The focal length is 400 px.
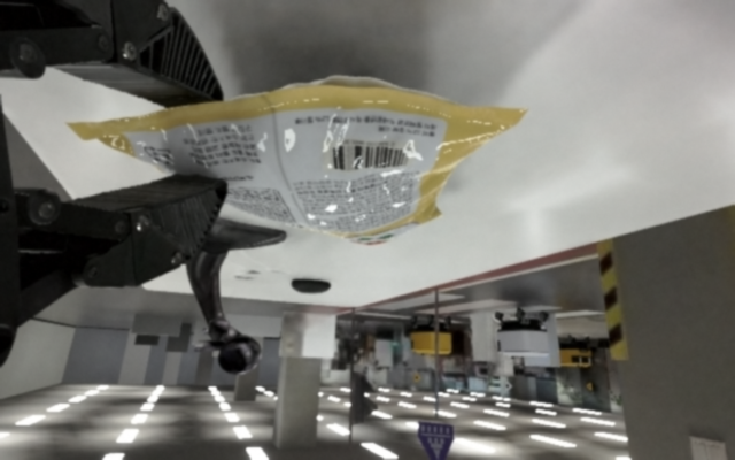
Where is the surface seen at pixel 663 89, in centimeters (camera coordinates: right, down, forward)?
(16.7, -7.9, 22.5)

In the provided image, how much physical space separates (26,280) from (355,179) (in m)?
0.123

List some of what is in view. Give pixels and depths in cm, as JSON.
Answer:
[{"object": "yellow snack bag", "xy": [269, 145], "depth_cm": 16.5}, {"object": "black scanner stand", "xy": [204, 270], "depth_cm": 48.2}]

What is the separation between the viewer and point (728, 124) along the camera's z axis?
25.4 centimetres

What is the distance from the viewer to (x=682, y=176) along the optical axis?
324 mm

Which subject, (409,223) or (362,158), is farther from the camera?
(409,223)

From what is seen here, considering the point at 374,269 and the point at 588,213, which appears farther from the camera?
the point at 374,269

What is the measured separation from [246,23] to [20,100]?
0.183m

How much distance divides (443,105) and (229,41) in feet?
0.415

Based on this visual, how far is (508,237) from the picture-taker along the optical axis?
498mm

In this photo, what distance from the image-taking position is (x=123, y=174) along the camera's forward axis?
36.5 centimetres

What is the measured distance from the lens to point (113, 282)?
11.6 centimetres

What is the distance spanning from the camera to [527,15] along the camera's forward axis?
0.596 feet

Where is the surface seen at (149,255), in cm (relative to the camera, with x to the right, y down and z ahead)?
(-7.3, 0.9, 13.3)

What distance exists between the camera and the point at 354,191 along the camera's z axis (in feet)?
0.643

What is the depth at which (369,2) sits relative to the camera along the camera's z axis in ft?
0.586

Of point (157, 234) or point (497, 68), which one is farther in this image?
point (497, 68)

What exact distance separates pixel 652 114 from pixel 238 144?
9.75 inches
